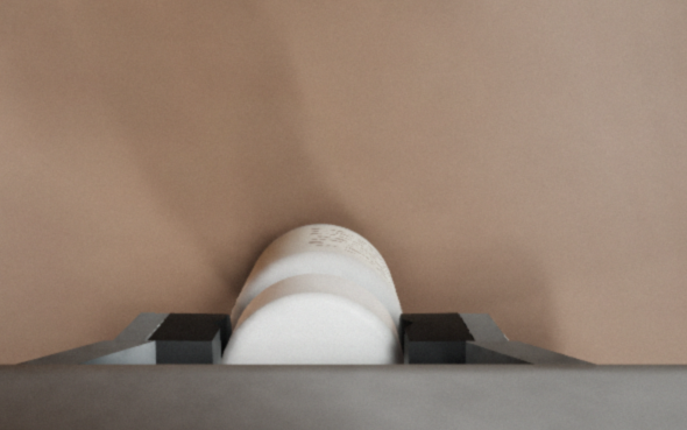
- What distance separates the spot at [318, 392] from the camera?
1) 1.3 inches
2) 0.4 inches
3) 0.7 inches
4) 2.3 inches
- 4) 2.3 inches
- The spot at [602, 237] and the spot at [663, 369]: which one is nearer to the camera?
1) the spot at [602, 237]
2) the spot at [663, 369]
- 2) the spot at [663, 369]
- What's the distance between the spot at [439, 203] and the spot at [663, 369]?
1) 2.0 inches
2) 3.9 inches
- 2) 3.9 inches
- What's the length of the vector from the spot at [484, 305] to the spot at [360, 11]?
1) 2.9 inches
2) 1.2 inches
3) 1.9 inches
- 1) 2.9 inches
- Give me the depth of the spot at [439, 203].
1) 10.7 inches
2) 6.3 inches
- 2) 6.3 inches
